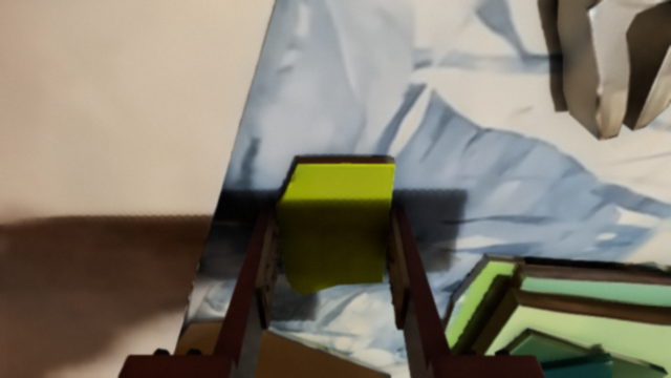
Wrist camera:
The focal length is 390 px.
how far between the large pale green tile at x=562, y=316 and the large mint tile at x=564, y=279
Answer in centimeters. Number only.
1.5
Please report the distance between the lens and the large pale green tile at x=562, y=316. Answer in centimeters. Number only.
16.0
distance from camera to the large mint tile at x=564, y=279? Answer in centimeters. Number only.
16.1
What is the true 3D distance from the surface at x=282, y=315 to the surface at x=19, y=122? Answer in centimeters. Number only.
13.1
What distance separates the yellow-green tile at x=318, y=197 from the camera? Answer in centimeters. Number only.
14.3
I need to know: is the surface at x=19, y=122 nearer the camera than the surface at x=622, y=312 is? Write 1 for yes and 0 for no.
1
